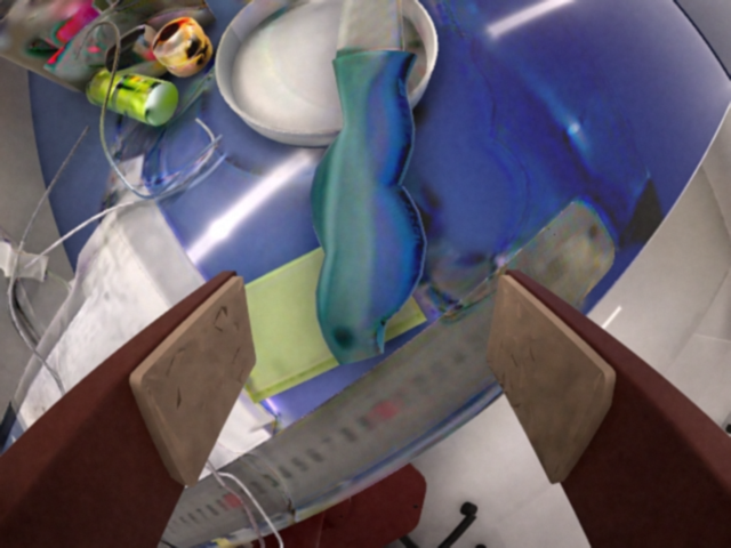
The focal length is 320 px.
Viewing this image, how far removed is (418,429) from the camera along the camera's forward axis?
0.134 metres

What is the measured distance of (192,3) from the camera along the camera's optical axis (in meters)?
0.113

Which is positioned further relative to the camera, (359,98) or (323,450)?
(323,450)

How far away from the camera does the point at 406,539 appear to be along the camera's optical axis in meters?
0.808

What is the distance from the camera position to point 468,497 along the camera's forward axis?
0.896 metres

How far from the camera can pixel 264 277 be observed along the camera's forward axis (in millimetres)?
133

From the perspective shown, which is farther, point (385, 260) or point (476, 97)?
point (476, 97)

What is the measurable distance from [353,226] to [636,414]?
91 millimetres

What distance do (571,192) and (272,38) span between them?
6.71 inches

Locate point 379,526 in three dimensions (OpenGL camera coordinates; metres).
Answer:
(0.038, -0.668, -0.674)

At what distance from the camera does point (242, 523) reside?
0.446 ft

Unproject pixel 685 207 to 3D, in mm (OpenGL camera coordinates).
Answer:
(1362, 284, -874)

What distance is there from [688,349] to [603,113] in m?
1.529

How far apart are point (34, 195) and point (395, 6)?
0.230m

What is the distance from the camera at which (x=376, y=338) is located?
0.342 ft

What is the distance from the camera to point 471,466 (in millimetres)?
895

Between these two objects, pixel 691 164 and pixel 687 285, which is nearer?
pixel 691 164
